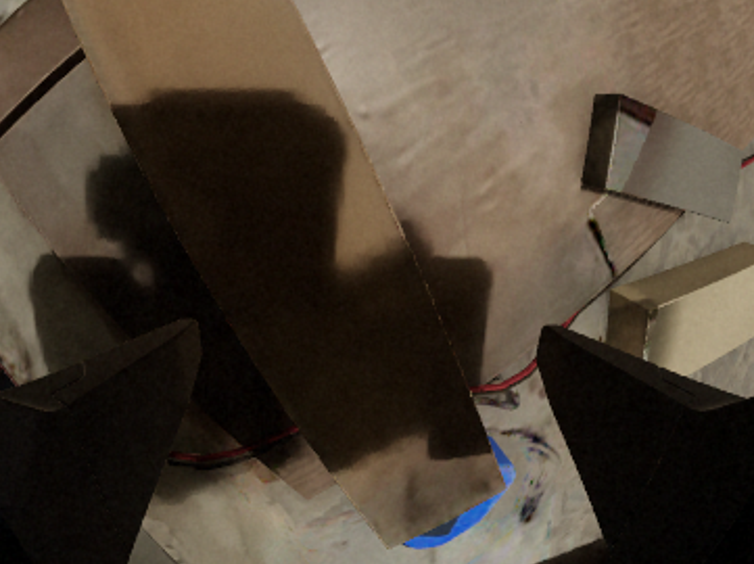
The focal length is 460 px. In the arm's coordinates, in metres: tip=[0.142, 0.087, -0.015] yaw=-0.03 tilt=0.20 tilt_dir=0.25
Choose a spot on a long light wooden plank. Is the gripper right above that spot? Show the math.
Long light wooden plank: pixel (351, 354)
Where the gripper would land: (354, 311)
Error right in the image: about -0.001 m
Error up in the image: about -0.013 m
Image right, in the arm's axes = (cos(yaw), sin(yaw)) = (cos(-0.03), sin(-0.03)) = (1.000, -0.030)
Image up, in the arm's axes = (-sin(yaw), cos(yaw)) = (0.030, 1.000)
Move = error right * image right + error up * image up = -0.001 * (1.000, -0.030) + (-0.013) * (0.030, 1.000) = (-0.001, -0.013) m
New position = tip + move = (0.142, 0.087) + (-0.001, -0.013) = (0.141, 0.074) m
Length of the move = sqrt((-0.001)^2 + (-0.013)^2) = 0.013 m
Lined up (within 0.02 m)? 0.013 < 0.02, so yes
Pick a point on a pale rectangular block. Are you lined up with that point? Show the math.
Pale rectangular block: pixel (661, 312)
Where the gripper would land: (354, 311)
Error right in the image: about 0.174 m
Error up in the image: about -0.030 m
Image right, in the arm's axes = (cos(yaw), sin(yaw)) = (cos(-0.03), sin(-0.03)) = (1.000, -0.030)
Image up, in the arm's axes = (-sin(yaw), cos(yaw)) = (0.030, 1.000)
Move = error right * image right + error up * image up = 0.174 * (1.000, -0.030) + (-0.030) * (0.030, 1.000) = (0.173, -0.035) m
New position = tip + move = (0.142, 0.087) + (0.173, -0.035) = (0.315, 0.052) m
Length of the move = sqrt(0.173^2 + (-0.035)^2) = 0.177 m
Lined up (within 0.02 m)? 0.177 >= 0.02, so no
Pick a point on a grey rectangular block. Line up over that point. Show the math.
Grey rectangular block: pixel (640, 136)
Where the gripper would land: (354, 311)
Error right in the image: about 0.133 m
Error up in the image: about 0.058 m
Image right, in the arm's axes = (cos(yaw), sin(yaw)) = (cos(-0.03), sin(-0.03)) = (1.000, -0.030)
Image up, in the arm's axes = (-sin(yaw), cos(yaw)) = (0.030, 1.000)
Move = error right * image right + error up * image up = 0.133 * (1.000, -0.030) + 0.058 * (0.030, 1.000) = (0.135, 0.054) m
New position = tip + move = (0.142, 0.087) + (0.135, 0.054) = (0.277, 0.141) m
Length of the move = sqrt(0.135^2 + 0.054^2) = 0.145 m
Lined up before the move (within 0.02 m)? 0.145 >= 0.02, so no
